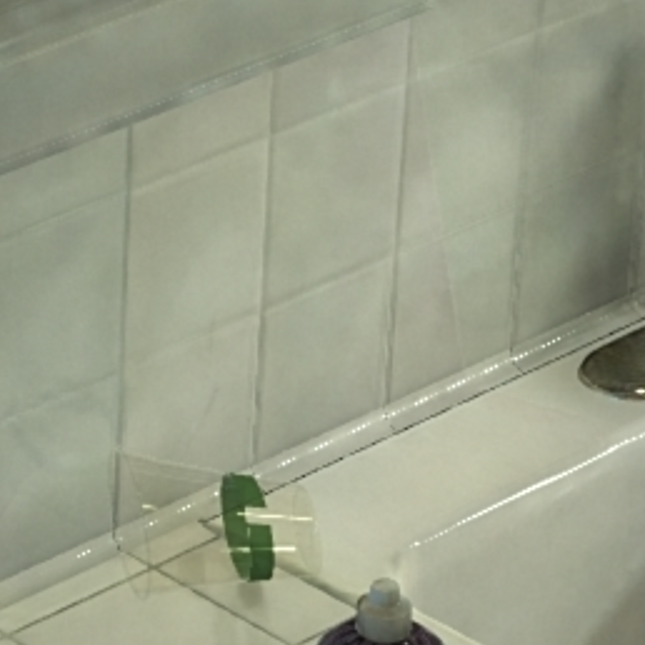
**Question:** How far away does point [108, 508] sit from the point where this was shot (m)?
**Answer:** 2.8 m

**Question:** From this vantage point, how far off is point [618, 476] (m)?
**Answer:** 3.0 m

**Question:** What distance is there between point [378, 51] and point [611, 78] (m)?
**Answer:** 0.2 m

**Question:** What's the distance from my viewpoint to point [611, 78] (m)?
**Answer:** 3.0 m

